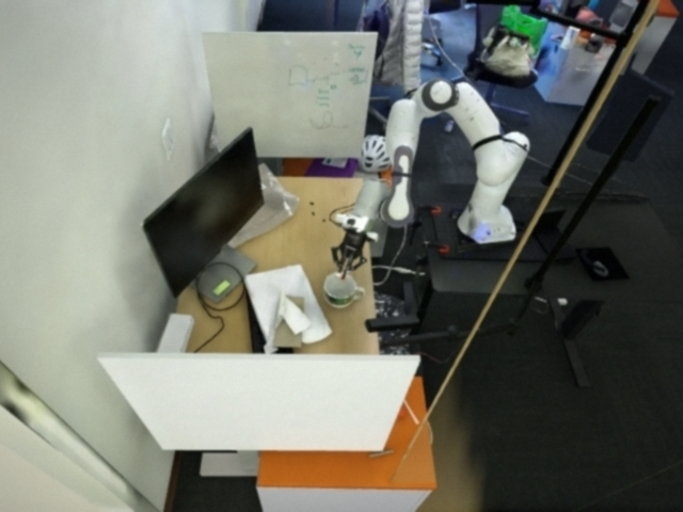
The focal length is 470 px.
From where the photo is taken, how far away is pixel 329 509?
1786mm

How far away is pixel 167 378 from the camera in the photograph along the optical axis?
43.29 inches

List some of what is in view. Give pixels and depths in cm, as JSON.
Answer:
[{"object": "white rectangular sheet", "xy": [261, 298], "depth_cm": 170.6}, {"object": "white napkin", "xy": [296, 320], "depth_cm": 165.4}, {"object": "black monitor", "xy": [235, 197], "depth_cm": 165.4}]

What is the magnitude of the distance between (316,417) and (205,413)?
0.30 metres

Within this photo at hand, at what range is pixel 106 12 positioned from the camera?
48.28 inches

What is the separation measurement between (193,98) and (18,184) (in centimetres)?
141.9

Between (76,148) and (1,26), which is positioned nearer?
(1,26)

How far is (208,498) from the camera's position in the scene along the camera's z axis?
196.7cm

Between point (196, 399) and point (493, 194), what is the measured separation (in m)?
1.20

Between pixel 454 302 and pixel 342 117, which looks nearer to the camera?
pixel 342 117

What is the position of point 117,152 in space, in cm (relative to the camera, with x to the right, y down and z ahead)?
(-63.9, -29.7, 132.3)

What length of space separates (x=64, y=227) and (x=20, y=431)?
436 millimetres

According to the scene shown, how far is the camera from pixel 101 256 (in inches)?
48.64

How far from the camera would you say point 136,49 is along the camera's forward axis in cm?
144.1

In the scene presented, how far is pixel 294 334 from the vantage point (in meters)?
1.64

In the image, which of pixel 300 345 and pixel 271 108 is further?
pixel 271 108

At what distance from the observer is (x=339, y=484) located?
1528mm

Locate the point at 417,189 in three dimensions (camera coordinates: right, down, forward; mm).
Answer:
(334, -294, 2106)
